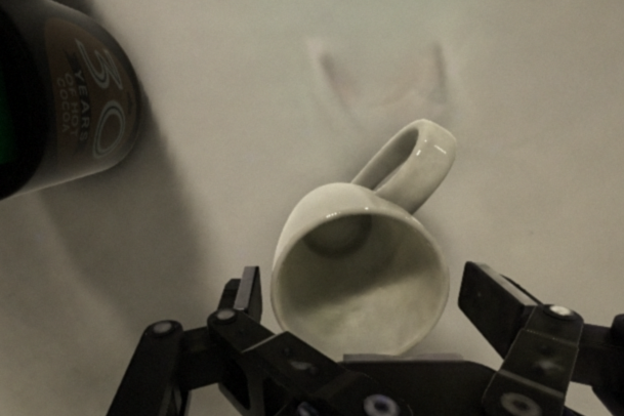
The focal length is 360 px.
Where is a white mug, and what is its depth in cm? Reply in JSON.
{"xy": [349, 273], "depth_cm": 21.8}
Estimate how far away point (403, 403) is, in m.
0.068
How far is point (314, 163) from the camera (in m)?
0.223
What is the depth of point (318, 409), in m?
0.072
